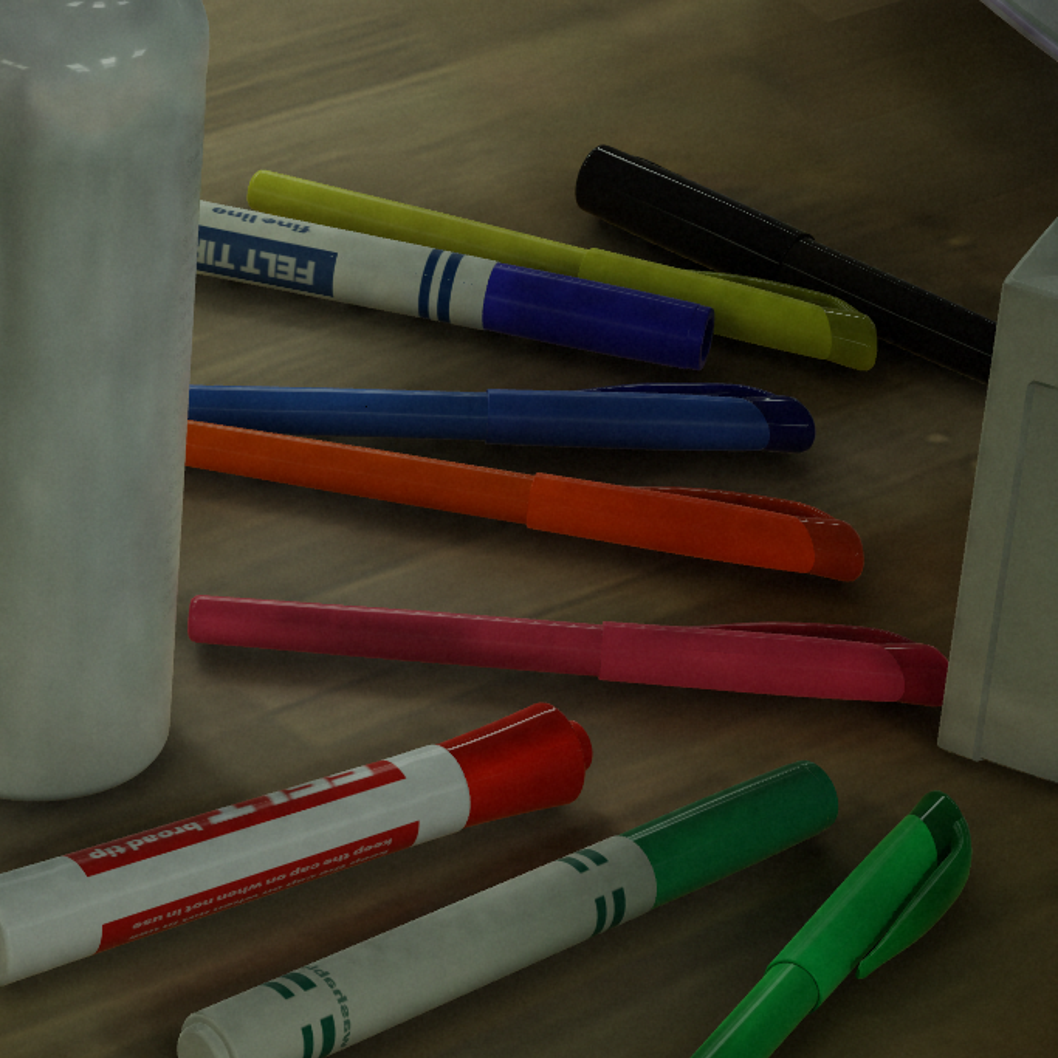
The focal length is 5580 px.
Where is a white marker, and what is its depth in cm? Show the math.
Position in the image: (295, 1004)
Opposite edges: (399, 926), (434, 1008)
Size in the image = sqrt((434 - 399)^2 + (1008 - 926)^2) = 89 px
Actual size ≈ 1.4 cm
Distance from the camera = focal length * actual size / size in the image = 5580 * 1.4 / 89 = 87.8 cm
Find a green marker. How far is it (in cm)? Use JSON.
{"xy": [755, 1026], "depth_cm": 89.8}
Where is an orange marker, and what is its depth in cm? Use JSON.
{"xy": [394, 480], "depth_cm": 104.8}
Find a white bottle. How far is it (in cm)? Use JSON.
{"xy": [3, 133], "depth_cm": 89.5}
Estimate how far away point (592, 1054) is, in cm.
90.7
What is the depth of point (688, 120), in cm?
120.6
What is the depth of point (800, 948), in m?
0.92
